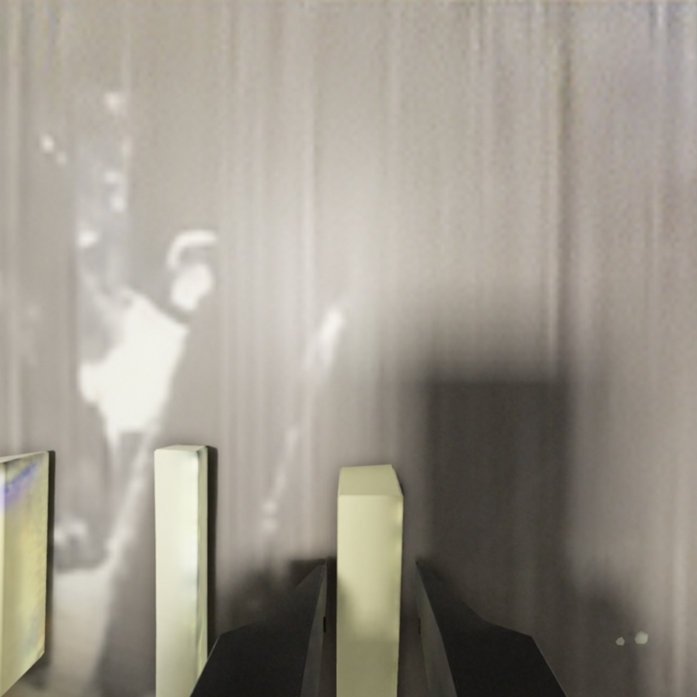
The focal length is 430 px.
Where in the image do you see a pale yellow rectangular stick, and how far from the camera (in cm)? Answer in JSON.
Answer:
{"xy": [366, 525], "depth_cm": 8.5}

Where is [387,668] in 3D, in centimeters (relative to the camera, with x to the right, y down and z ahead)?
(0.8, 6.2, 8.4)

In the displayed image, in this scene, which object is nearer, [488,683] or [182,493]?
[488,683]

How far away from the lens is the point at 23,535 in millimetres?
89

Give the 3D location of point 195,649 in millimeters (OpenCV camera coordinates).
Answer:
(-31, 61, 88)

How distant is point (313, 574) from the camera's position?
8.5 cm

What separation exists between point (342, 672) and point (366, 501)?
0.107ft

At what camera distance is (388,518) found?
0.085 m

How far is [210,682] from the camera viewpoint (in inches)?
1.99

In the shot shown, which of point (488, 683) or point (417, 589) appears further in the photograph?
point (417, 589)

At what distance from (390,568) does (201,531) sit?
4.0 centimetres

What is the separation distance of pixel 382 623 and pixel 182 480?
4.8 centimetres

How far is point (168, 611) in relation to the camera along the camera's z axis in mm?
88

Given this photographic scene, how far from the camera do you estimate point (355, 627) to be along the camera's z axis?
8.3 cm

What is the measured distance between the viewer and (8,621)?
86mm

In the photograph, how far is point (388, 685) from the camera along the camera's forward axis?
0.084 m

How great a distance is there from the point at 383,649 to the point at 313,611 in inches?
1.09
